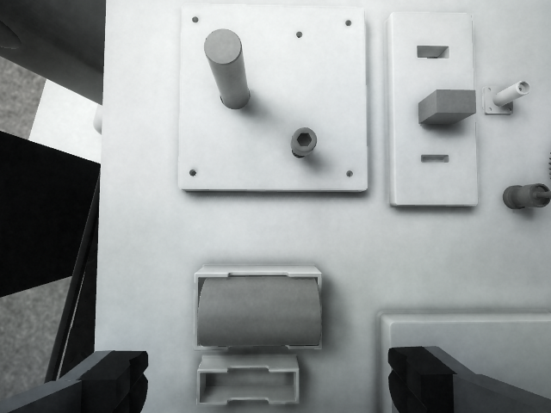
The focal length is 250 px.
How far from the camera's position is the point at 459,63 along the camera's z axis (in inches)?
5.98

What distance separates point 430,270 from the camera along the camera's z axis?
0.154 meters

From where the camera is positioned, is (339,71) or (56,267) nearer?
(339,71)

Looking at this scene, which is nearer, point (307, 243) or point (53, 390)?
point (53, 390)

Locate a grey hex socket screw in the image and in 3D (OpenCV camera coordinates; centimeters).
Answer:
[301, 140], at (1.4, -3.4, 13.1)

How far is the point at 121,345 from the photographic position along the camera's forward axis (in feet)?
0.474

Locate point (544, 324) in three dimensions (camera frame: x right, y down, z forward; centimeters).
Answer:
(14.8, 6.5, 14.1)

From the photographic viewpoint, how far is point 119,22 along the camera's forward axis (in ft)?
0.502

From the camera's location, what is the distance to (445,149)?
14.9cm

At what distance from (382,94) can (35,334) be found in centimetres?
130.0

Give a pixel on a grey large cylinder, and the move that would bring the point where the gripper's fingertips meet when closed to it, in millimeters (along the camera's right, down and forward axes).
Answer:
(219, 323), offset (-24, 0, 33)

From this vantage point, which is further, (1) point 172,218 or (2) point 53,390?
(1) point 172,218

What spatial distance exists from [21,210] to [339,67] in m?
0.288

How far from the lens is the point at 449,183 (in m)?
0.148

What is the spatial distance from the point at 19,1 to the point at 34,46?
63 mm

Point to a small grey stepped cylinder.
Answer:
(516,192)

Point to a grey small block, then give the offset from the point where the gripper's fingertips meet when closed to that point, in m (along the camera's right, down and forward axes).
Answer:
[432, 106], offset (0.086, -0.107, 0.054)

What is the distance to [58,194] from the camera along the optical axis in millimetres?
260

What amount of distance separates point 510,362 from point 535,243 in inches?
2.83

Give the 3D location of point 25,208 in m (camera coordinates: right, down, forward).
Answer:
(-0.228, 0.002, 0.226)

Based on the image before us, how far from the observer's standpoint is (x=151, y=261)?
14.7 centimetres
